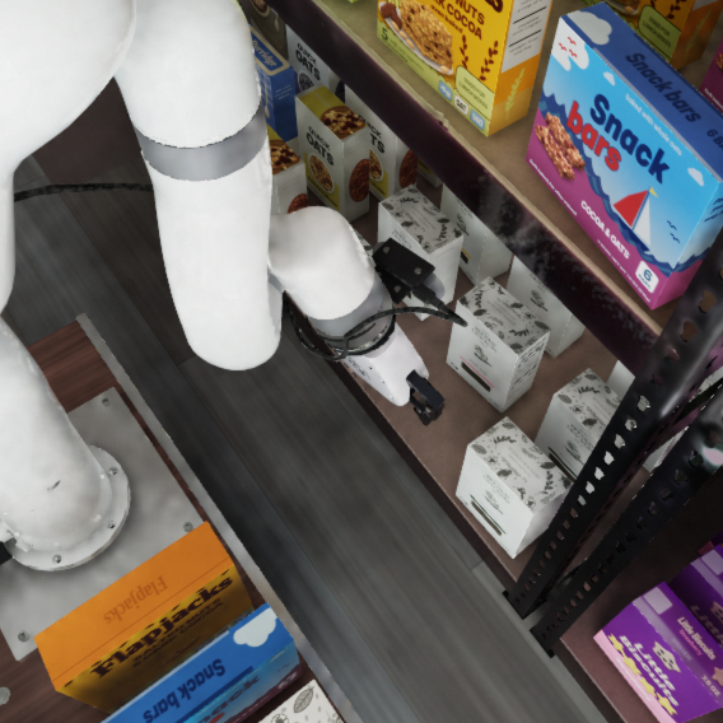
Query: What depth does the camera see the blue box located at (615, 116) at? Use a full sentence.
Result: The blue box located at (615, 116) appears at a camera distance of 20.9 inches.
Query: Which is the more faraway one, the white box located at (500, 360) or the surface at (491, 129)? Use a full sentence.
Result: Given the white box located at (500, 360) and the surface at (491, 129), the farther one from the lens is the white box located at (500, 360).
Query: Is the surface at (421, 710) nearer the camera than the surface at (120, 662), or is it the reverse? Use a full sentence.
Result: Comparing the surface at (421, 710) with the surface at (120, 662), the nearer to the camera is the surface at (120, 662).
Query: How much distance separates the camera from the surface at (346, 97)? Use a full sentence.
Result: The z-distance from the camera to the surface at (346, 97) is 53.3 inches.
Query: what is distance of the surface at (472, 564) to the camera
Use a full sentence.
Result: From the lens, the surface at (472, 564) is about 48.9 inches away.
